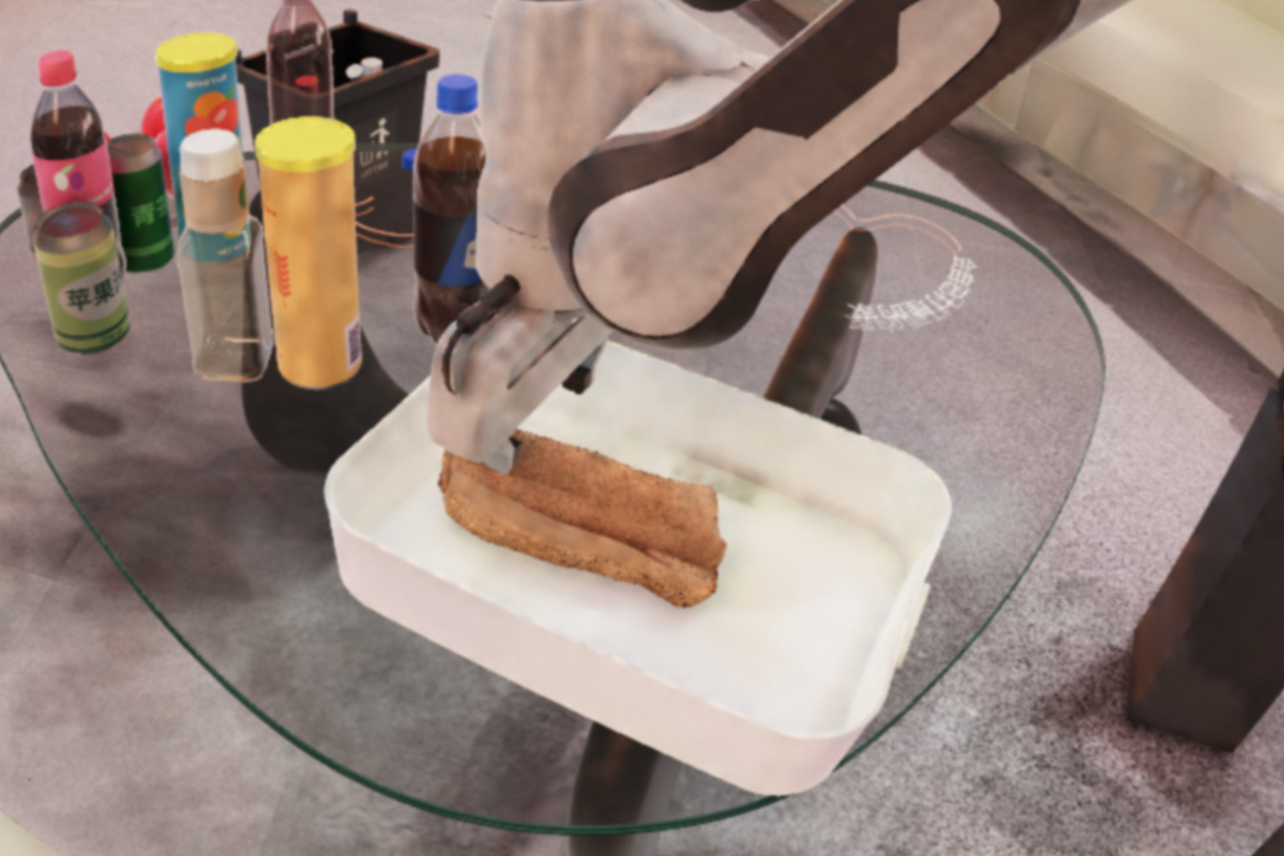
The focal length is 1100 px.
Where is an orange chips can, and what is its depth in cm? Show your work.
Pixel: (297, 283)
Endpoints: (304, 116), (312, 389)
Apparent span = sqrt((312 - 304)**2 + (389 - 116)**2) = 273 px
Real span ~ 21.0 cm
Distance = focal length * real span / apparent span = 1100 * 21.0 / 273 = 84.6 cm
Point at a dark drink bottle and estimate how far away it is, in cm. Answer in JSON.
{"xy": [63, 123], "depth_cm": 80.0}
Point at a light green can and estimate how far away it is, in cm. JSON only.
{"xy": [90, 307], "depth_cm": 82.2}
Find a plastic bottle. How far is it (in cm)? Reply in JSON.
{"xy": [290, 58], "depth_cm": 98.5}
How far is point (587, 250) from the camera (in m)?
0.452
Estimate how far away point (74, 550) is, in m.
1.177
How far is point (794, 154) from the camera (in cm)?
40.9
